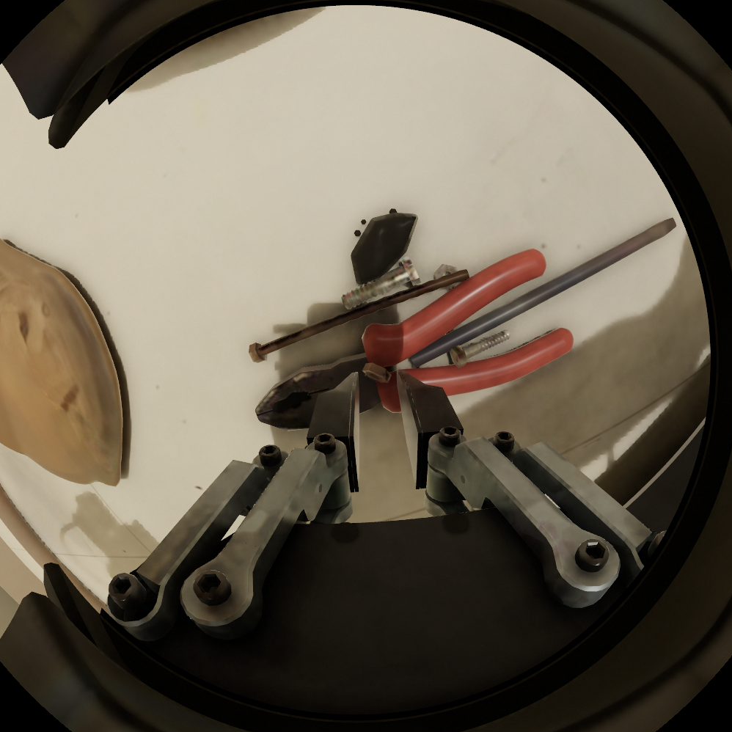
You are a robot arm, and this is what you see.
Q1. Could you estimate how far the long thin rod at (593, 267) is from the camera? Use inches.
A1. Approximately 5 in.

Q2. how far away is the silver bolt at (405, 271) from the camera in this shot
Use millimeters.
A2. I'd say 140 mm.

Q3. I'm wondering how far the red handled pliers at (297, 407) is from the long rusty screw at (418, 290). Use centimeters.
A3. approx 8 cm

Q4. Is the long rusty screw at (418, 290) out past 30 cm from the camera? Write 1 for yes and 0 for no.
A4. 0

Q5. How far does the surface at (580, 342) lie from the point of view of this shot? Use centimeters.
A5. It's roughly 16 cm from the lens.

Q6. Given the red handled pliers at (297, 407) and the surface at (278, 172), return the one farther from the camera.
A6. Farther: the red handled pliers at (297, 407)

